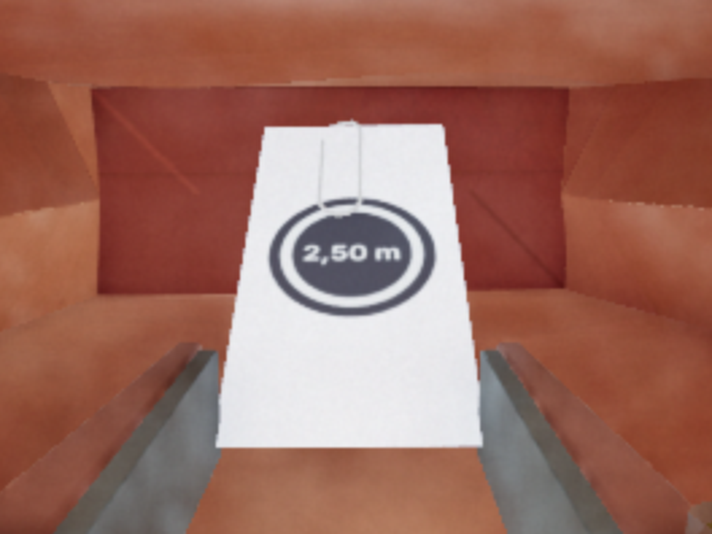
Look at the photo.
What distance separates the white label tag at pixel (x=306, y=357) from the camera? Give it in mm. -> Approx. 129 mm.
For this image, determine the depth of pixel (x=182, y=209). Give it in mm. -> Approx. 346 mm.
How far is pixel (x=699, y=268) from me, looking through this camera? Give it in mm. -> Approx. 188 mm.
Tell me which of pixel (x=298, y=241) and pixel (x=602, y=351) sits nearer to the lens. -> Pixel (x=298, y=241).
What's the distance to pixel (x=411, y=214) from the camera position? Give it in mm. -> Approx. 156 mm.
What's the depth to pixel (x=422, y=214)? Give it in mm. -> Approx. 156 mm.
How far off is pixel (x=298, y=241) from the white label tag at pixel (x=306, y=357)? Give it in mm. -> Approx. 31 mm.
